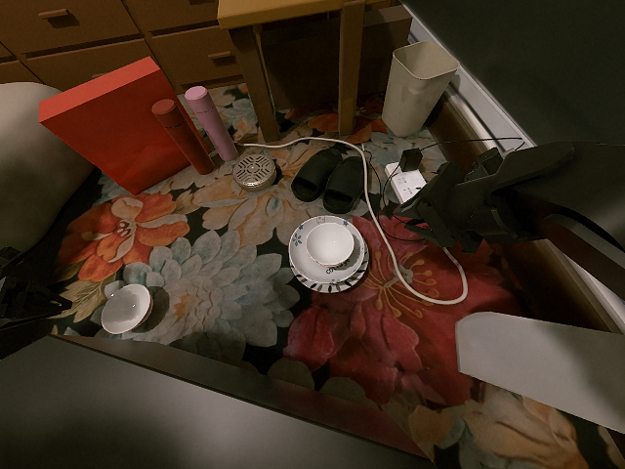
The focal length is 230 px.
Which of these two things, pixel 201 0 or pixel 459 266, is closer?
pixel 459 266

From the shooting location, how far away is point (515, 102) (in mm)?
526

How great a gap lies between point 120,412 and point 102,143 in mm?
661

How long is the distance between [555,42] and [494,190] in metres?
0.491

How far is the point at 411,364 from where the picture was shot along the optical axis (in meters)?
0.463

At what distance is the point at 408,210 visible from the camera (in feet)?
0.963

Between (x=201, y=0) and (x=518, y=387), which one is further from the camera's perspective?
(x=201, y=0)

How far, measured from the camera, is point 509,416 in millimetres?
413

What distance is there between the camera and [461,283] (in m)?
0.531

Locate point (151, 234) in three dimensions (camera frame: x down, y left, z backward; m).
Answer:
(0.001, 0.477, -0.669)

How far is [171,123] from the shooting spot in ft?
1.950

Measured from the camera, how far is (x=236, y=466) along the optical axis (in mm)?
223

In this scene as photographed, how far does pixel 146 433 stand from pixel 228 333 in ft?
0.920

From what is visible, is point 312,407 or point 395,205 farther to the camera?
point 395,205

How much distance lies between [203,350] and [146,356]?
200mm

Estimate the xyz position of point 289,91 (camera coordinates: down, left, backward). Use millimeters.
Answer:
(-540, 87, -850)

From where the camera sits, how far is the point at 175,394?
25.6 centimetres
